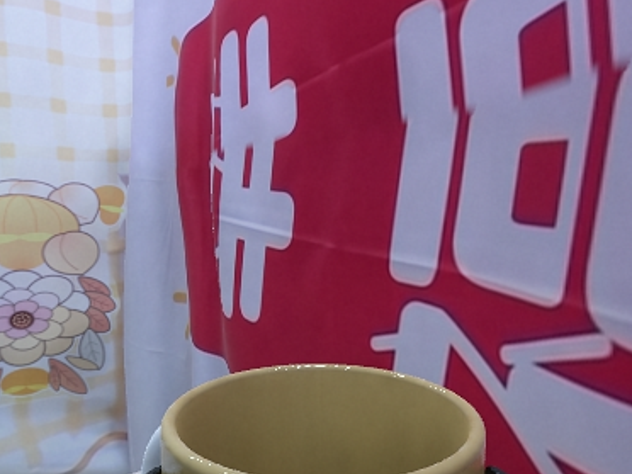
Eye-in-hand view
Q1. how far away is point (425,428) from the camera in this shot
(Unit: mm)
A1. 149 mm

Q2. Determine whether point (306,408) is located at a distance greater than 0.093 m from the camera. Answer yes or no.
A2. yes

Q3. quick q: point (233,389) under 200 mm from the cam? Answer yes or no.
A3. yes

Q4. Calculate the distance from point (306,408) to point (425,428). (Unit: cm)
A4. 4.3 cm

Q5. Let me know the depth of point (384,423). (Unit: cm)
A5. 16.2 cm

